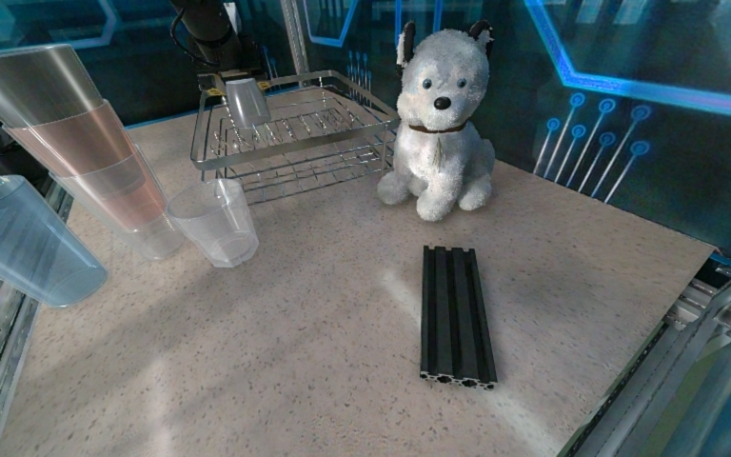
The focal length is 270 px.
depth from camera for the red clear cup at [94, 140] About 267 mm.
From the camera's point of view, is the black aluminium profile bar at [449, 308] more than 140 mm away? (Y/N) Y
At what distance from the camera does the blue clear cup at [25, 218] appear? That's 266 mm.
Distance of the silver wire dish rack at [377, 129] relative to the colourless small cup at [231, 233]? They're about 244 mm apart.
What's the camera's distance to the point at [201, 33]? Approximately 350 mm.
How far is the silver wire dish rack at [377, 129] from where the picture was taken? Depth: 395 mm.
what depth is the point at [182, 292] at It's about 328 mm away.
